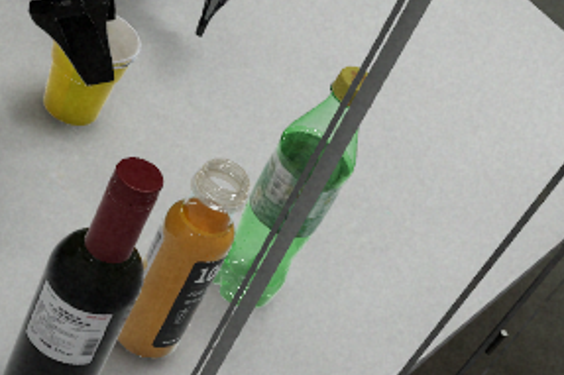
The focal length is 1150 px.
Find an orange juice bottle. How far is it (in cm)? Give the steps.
Pixel: (173, 289)
Edge pixels: (151, 242), (216, 274)
Apparent size = sqrt((216 - 151)**2 + (274 - 242)**2) = 72 px
True size ~ 5.2 cm
Distance from the camera = focal length * true size / apparent size = 1150 * 5.2 / 72 = 83.1 cm
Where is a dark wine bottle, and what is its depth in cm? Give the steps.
Pixel: (87, 321)
Edge pixels: (35, 289), (123, 326)
Apparent size = sqrt((123 - 35)**2 + (326 - 289)**2) = 95 px
True size ~ 6.0 cm
Distance from the camera = focal length * true size / apparent size = 1150 * 6.0 / 95 = 72.6 cm
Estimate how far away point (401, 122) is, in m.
1.28
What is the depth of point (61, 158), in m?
0.99
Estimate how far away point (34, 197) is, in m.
0.95
